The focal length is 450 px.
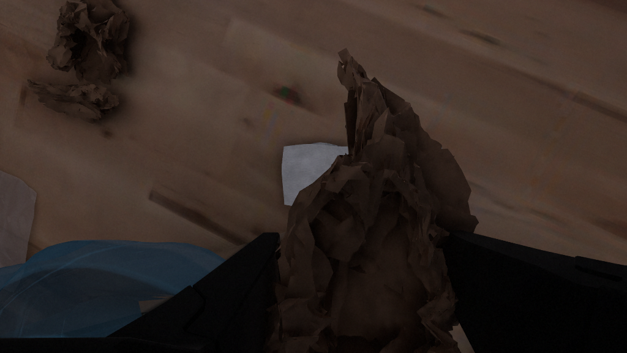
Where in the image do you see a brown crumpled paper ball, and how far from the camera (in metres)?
(87, 30), 0.362 metres

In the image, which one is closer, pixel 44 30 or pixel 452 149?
pixel 452 149

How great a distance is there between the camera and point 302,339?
0.282 feet

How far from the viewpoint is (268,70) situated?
368mm

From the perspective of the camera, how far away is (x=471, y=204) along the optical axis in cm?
34.5

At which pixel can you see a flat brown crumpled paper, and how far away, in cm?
(72,102), 38.8 cm

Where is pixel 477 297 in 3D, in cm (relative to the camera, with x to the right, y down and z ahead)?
(3.2, 2.4, 8.9)

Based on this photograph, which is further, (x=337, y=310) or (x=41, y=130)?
(x=41, y=130)

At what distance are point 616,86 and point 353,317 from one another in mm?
304

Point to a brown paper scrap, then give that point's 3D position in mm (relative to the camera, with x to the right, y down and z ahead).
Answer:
(327, 216), at (3, 7, 81)

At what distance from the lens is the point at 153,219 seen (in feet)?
1.348

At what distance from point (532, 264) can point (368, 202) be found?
27 mm

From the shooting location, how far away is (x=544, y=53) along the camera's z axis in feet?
1.052

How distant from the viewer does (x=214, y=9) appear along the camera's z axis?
37.2cm

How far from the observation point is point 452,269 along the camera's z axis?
10.1cm

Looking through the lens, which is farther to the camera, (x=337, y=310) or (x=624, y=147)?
(x=624, y=147)

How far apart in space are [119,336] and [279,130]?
31.8 centimetres

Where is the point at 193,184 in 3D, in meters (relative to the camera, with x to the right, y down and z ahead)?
(-0.105, 0.007, 0.397)

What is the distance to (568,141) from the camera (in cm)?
32.4

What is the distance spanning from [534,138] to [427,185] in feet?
0.871
